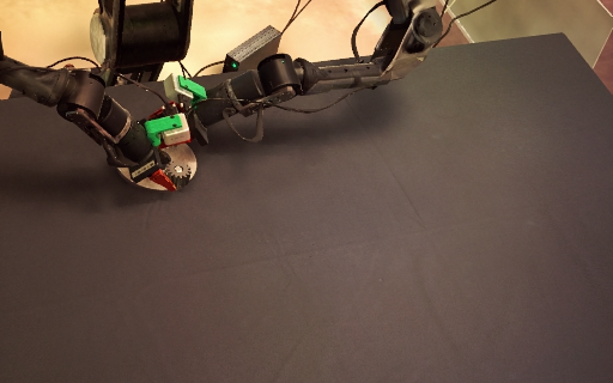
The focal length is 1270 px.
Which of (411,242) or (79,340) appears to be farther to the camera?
(411,242)

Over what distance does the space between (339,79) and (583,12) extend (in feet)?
3.41

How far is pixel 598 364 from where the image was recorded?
2035mm

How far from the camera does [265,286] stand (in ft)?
6.55

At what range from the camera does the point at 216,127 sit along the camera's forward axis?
7.300ft

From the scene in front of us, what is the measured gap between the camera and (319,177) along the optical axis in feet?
7.20

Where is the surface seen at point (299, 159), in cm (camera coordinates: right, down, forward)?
(-1.1, -5.5, 221.5)

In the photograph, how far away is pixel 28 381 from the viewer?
178.1cm

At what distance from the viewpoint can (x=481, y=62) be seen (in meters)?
2.52

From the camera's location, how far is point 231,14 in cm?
391.6

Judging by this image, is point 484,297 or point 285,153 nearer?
point 484,297

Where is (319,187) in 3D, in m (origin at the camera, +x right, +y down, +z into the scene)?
(0.022, -0.007, 2.177)

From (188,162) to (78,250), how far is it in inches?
10.72

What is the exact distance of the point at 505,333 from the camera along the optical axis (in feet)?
6.69

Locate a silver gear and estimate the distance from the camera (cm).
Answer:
(183, 181), 208.5 cm

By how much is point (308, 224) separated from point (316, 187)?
0.09 metres

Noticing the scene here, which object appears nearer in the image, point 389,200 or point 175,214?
point 175,214

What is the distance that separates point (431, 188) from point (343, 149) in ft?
0.56
